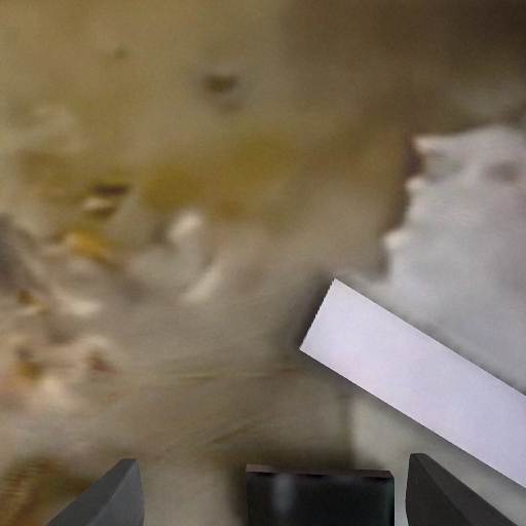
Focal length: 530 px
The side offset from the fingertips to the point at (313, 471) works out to 0.009 m to the right.
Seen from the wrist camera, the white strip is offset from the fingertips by 0.031 m to the right.
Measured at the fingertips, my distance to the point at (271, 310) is 0.037 m.
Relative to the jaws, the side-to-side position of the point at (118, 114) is 0.037 m to the left.
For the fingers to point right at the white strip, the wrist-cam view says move up.
